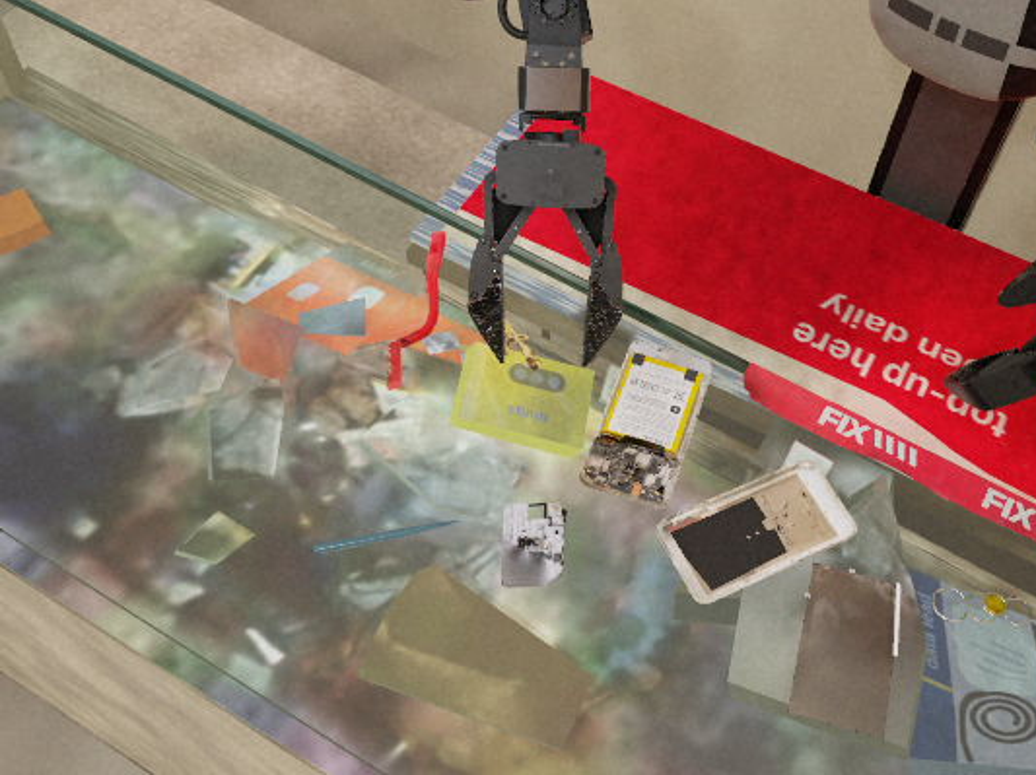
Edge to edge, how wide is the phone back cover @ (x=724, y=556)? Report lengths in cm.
about 8.0 cm
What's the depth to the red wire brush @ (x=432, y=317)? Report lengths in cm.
about 104.8 cm
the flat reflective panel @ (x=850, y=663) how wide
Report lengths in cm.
about 7.5 cm
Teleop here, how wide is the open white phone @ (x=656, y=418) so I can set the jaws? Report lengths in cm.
about 7.7 cm
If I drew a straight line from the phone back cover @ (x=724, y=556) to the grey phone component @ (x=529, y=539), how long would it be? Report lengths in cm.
about 15.8 cm
